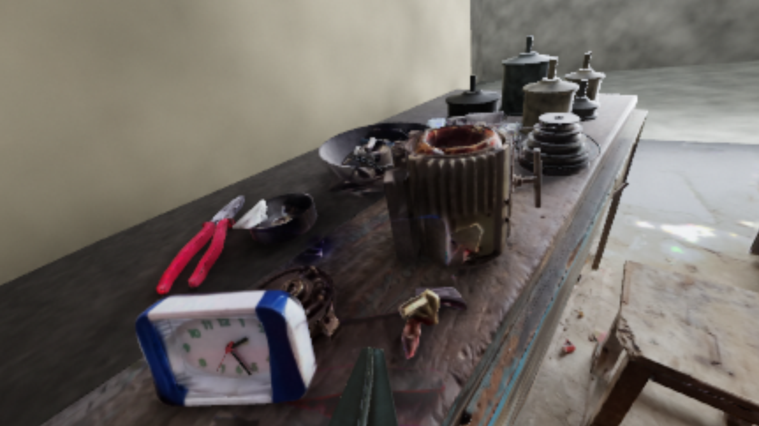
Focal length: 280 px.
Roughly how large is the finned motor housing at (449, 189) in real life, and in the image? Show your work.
True size ≈ 16.4 cm
Opposite edges: (449, 125), (449, 265)
Apparent size = 265 - 125 = 140 px
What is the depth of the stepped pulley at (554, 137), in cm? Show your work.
True size ≈ 10.7 cm
Opposite edges: (554, 112), (554, 175)
Apparent size = 175 - 112 = 63 px
Depth = focal length × true size / apparent size = 280 × 10.7 / 63 = 47.6 cm
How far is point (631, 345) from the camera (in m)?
0.560
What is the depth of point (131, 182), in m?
0.489
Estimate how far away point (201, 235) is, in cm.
41.6
